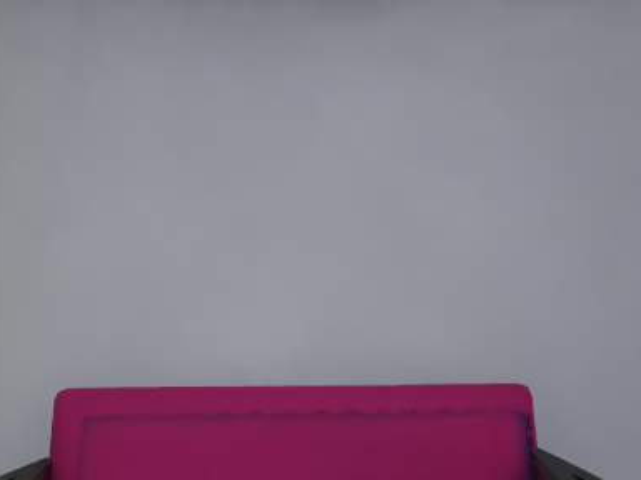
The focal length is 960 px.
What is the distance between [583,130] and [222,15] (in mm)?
79

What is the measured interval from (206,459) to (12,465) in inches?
2.61

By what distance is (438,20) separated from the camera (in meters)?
0.205

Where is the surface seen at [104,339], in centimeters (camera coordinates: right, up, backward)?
(-4.0, -1.8, -17.8)

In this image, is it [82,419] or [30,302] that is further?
[30,302]

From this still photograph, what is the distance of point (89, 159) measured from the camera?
0.629 feet

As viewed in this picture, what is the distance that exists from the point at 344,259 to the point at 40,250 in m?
0.059

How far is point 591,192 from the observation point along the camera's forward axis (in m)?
0.190

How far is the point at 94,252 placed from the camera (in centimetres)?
18.4

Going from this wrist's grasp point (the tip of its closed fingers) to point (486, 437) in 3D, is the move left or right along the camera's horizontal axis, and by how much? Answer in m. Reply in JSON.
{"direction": "right", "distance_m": 0.024}

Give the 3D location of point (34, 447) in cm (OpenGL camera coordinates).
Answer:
(-5.1, -3.7, -17.0)

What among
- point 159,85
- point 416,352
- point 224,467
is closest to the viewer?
point 224,467

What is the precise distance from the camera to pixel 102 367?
0.176 m

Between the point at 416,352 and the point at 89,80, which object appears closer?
the point at 416,352

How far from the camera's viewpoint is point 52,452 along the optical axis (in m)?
0.118

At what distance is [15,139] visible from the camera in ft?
0.634

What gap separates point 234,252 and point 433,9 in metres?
0.069

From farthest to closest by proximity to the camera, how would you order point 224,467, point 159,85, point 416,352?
point 159,85 → point 416,352 → point 224,467

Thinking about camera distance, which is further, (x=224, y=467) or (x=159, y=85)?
(x=159, y=85)

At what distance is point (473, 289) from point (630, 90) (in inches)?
2.20

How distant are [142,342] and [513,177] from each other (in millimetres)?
79

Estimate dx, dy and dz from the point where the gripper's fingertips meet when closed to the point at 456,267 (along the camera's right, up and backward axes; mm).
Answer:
(29, 30, -60)

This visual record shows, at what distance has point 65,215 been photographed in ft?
0.614

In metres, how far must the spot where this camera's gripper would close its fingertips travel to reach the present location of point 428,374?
0.058

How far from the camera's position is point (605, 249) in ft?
0.609

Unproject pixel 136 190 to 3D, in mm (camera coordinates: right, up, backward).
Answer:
(-37, 10, -189)
